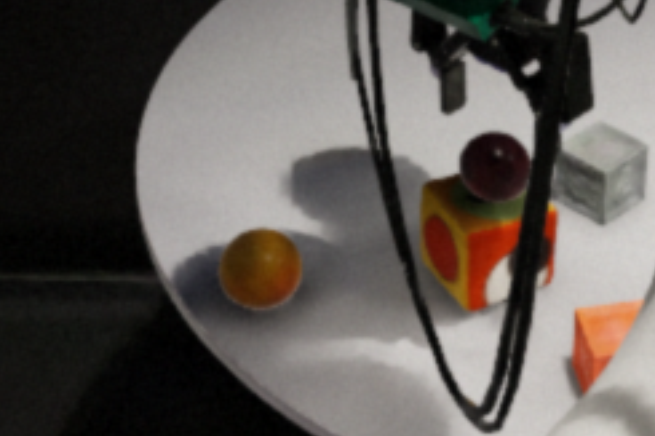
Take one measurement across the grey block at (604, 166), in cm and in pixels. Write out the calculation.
Real size ≈ 7.5 cm
Endpoints: (581, 213), (622, 131)
Size in the image = √((622 − 581)² + (213 − 131)²) = 92 px
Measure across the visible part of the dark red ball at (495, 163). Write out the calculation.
Real size ≈ 5.2 cm
Endpoints: (495, 131), (495, 203)
Size in the image = 203 − 131 = 72 px
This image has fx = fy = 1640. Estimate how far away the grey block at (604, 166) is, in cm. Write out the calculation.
Depth = focal length × real size ÷ size in the image = 1640 × 7.5 ÷ 92 = 133.7 cm
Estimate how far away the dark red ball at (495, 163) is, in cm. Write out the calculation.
Depth = focal length × real size ÷ size in the image = 1640 × 5.2 ÷ 72 = 118.4 cm
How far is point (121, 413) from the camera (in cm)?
217.0
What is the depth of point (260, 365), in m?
1.180
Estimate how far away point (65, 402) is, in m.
2.181
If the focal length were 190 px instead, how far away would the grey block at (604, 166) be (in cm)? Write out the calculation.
Depth = focal length × real size ÷ size in the image = 190 × 7.5 ÷ 92 = 15.5 cm
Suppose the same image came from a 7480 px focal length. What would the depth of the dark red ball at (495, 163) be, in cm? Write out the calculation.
Depth = focal length × real size ÷ size in the image = 7480 × 5.2 ÷ 72 = 540.2 cm
